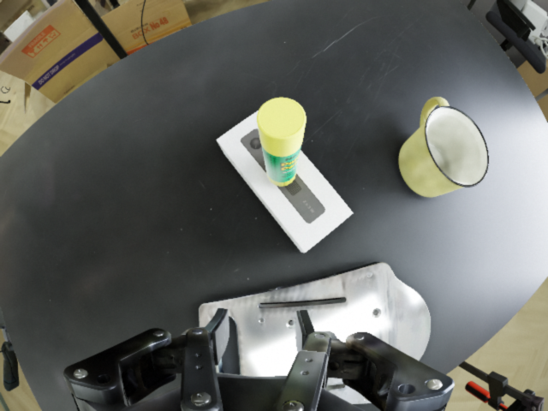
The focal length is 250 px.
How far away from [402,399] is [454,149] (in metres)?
0.322

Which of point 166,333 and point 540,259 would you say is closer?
point 166,333

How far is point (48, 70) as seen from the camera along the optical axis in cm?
81.9

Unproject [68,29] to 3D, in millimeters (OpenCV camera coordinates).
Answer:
(-996, -855, 714)

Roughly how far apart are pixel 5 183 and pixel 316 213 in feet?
2.082

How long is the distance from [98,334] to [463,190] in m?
0.574

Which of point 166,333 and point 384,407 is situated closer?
point 384,407

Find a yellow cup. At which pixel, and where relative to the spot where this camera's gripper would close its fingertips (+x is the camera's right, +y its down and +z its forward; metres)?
(456, 152), offset (0.248, -0.147, 0.112)

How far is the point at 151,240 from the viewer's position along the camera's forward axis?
0.966ft

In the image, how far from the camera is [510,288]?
26.4 centimetres

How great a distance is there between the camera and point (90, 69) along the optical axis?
3.334ft

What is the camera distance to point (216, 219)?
29.7cm

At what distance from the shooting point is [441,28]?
1.151ft

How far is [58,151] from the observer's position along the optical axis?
0.325 metres

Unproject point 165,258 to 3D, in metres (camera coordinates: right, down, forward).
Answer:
(-0.135, 0.066, 0.290)

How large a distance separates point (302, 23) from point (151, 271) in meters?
0.448

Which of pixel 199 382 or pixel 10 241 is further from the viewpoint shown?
pixel 10 241

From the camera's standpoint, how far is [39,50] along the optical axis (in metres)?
0.686

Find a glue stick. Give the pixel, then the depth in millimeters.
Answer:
(280,176), 220 millimeters
